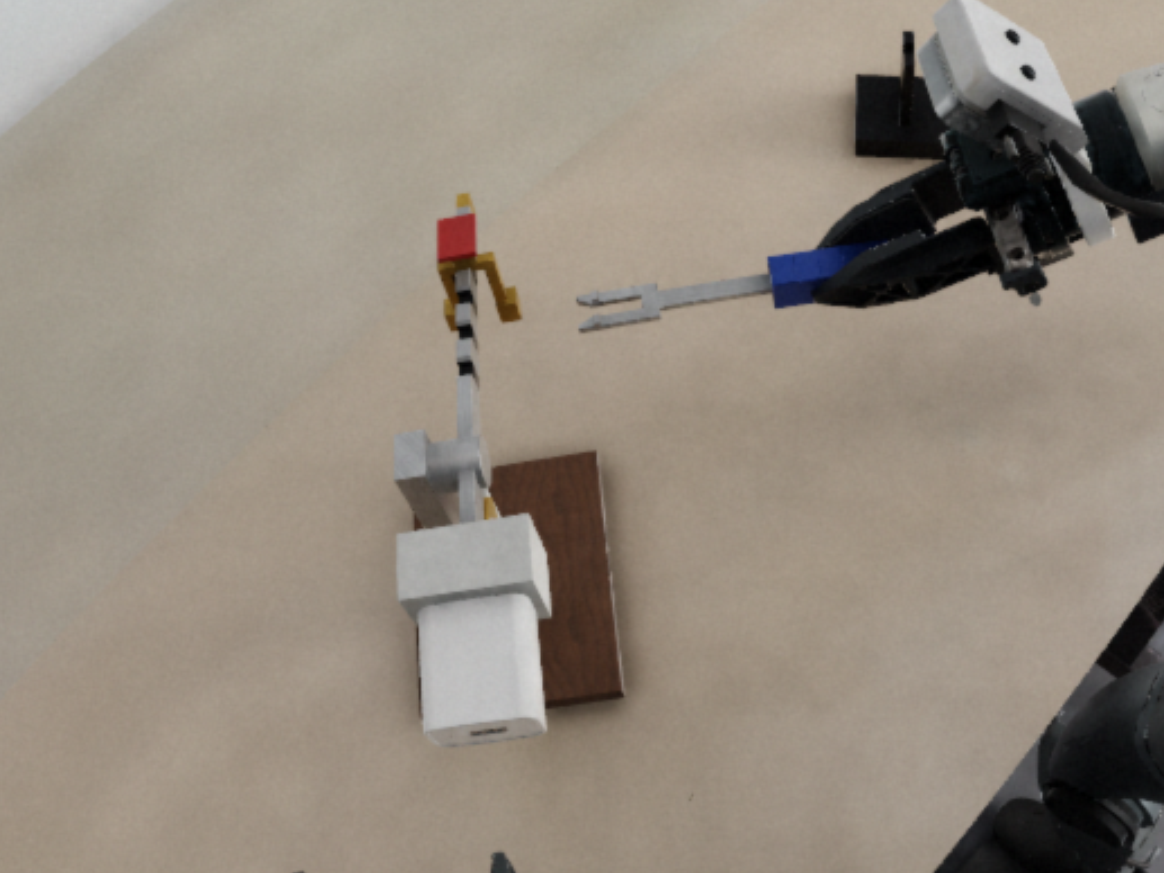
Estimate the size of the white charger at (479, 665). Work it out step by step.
Actual span ≈ 4.9 cm
Edges: (473, 598), (486, 743)
Span in pixels = √((486 - 473)² + (743 - 598)²) = 146 px
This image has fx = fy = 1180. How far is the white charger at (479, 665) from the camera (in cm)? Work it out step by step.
Distance from the camera = focal length × actual span / span in pixels = 1180 × 4.9 / 146 = 39.6 cm
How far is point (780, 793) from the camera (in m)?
0.485
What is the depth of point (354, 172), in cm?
66.7
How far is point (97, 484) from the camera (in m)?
0.571
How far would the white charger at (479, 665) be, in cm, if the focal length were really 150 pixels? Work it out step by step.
Distance from the camera = focal length × actual span / span in pixels = 150 × 4.9 / 146 = 5.0 cm
